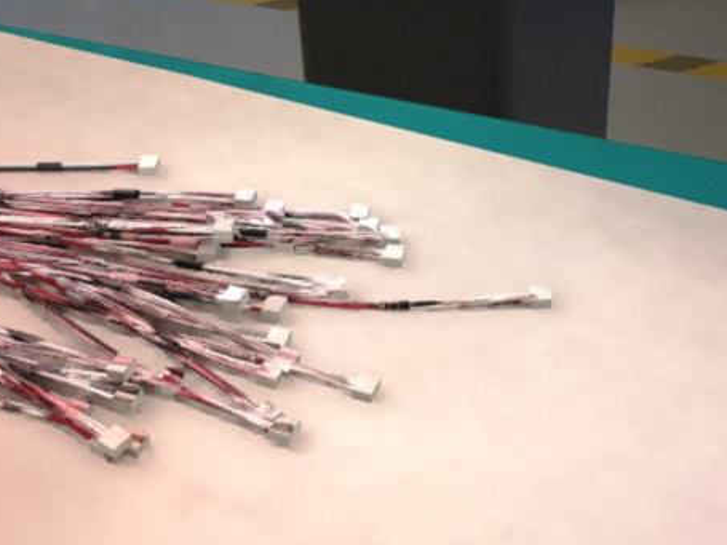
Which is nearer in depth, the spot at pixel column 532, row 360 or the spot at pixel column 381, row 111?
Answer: spot at pixel column 532, row 360
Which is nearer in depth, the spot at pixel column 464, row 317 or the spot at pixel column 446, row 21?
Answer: spot at pixel column 464, row 317
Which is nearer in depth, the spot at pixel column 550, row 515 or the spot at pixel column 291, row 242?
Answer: spot at pixel column 550, row 515
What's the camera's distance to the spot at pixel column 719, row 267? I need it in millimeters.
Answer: 439
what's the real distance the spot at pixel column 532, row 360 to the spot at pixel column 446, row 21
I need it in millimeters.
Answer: 468
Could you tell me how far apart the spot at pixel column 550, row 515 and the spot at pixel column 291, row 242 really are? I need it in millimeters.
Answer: 133
